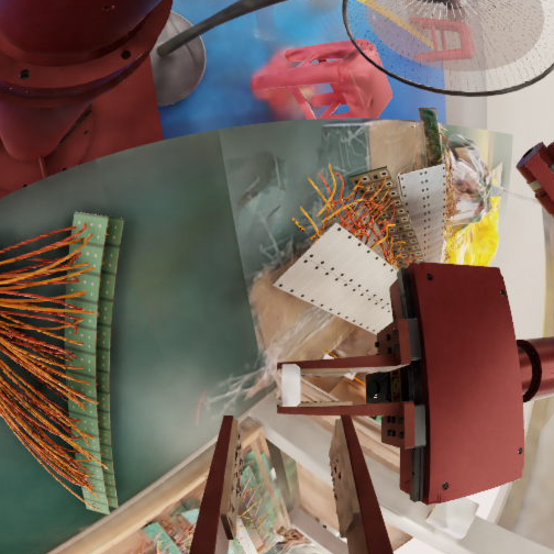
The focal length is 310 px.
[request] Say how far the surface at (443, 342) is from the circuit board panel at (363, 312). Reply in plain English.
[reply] Straight-line distance, the surface at (443, 342) to the circuit board panel at (363, 312): 21.6 centimetres.
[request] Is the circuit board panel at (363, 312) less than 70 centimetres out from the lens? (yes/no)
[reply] yes
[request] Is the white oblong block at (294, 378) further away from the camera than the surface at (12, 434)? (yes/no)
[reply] no
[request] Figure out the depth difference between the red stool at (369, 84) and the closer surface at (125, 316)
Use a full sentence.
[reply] In this image, the red stool at (369, 84) is behind the surface at (125, 316) by roughly 65.2 centimetres.
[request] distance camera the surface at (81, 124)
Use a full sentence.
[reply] The camera is separated from the surface at (81, 124) by 47.6 centimetres.
